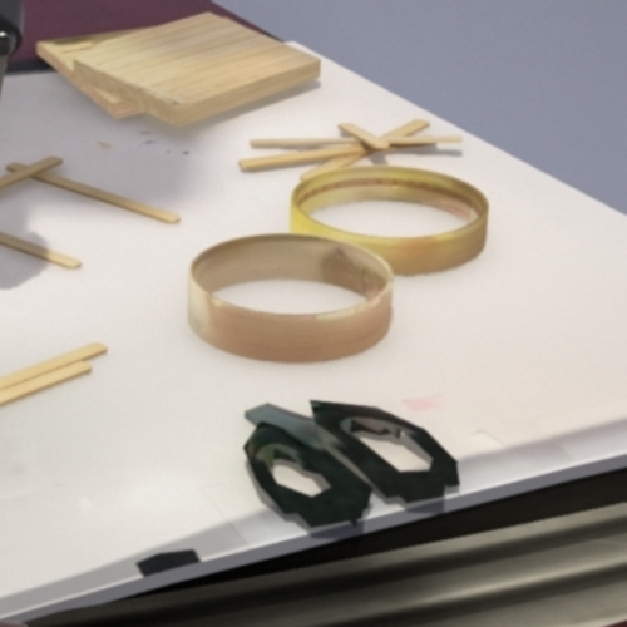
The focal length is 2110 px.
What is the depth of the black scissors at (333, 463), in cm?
81.2
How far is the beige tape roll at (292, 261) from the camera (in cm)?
92.1
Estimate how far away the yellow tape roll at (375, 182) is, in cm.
99.1
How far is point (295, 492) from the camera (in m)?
0.789
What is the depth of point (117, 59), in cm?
119.5
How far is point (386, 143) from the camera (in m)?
1.094
